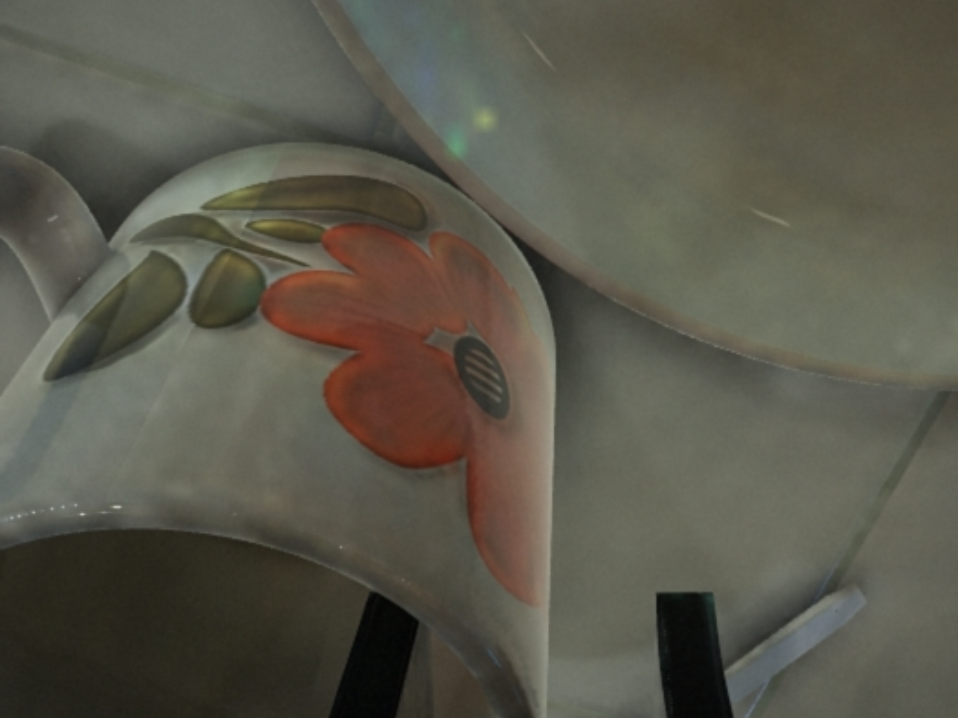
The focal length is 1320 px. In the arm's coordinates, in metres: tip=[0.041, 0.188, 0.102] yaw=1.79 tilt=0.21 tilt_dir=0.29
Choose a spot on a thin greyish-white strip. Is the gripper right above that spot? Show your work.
Thin greyish-white strip: at (796, 642)
Spot straight below the gripper: (545, 348)
Gap right in the picture ≈ 0.050 m
Gap up in the picture ≈ -0.064 m
Picture right, in the arm's axes = (cos(yaw), sin(yaw)) = (cos(1.79), sin(1.79)) = (-0.217, 0.976)
Picture up, in the arm's axes = (-sin(yaw), cos(yaw)) = (-0.976, -0.217)
Move = gap right × picture right + gap up × picture up = 0.050 × (-0.217, 0.976) + (-0.064) × (-0.976, -0.217) = (0.052, 0.063) m
New position = tip + move = (0.041, 0.188) + (0.052, 0.063) = (0.093, 0.251) m
Distance to move = √(0.052² + 0.063²) = 0.082 m
Lined up (within 0.02 m)? 0.082 ≥ 0.02, so no
